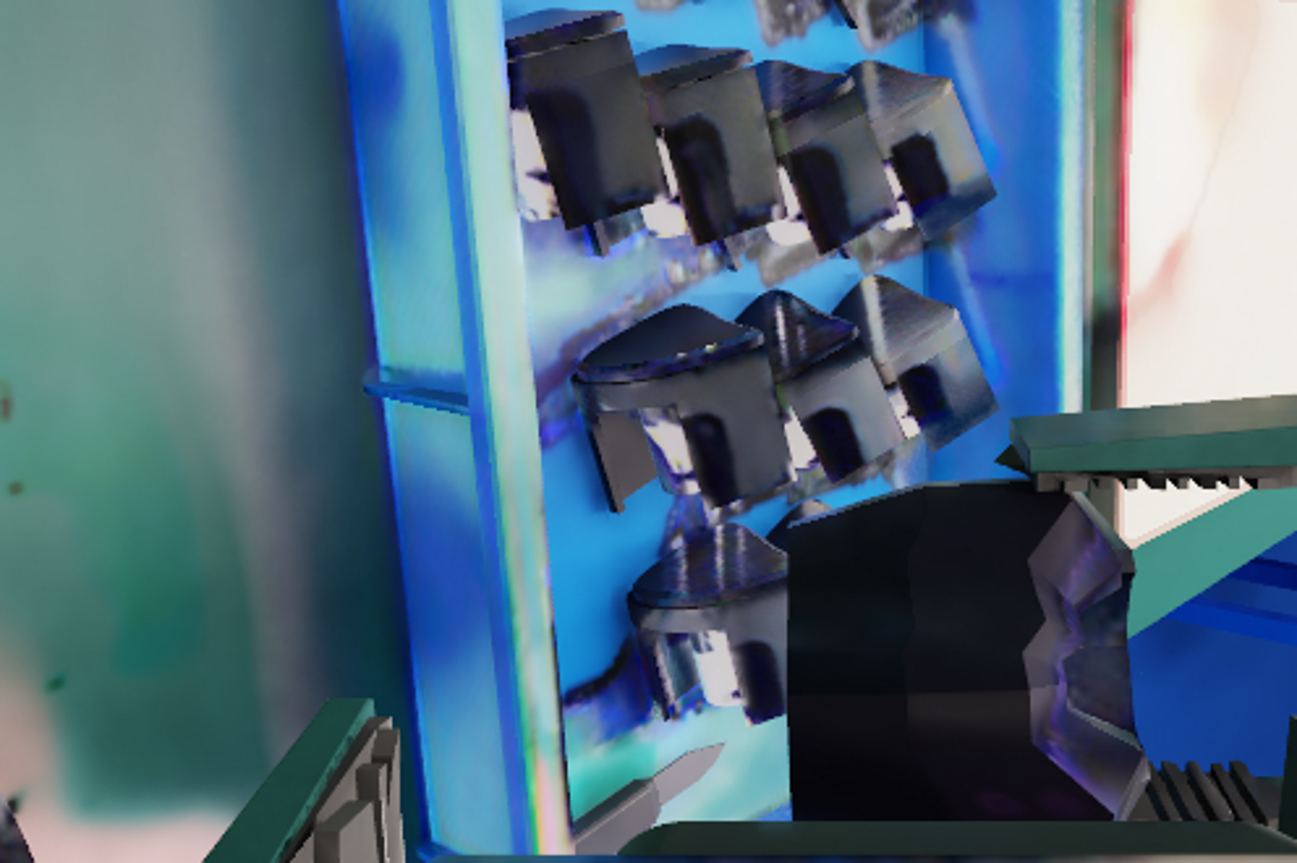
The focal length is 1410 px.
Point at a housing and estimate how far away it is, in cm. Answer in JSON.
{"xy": [717, 605], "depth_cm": 48.3}
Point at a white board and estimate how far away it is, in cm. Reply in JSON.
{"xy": [1272, 241], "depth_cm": 85.9}
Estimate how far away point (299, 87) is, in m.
0.39
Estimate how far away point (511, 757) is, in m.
0.39
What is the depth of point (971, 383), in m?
0.56
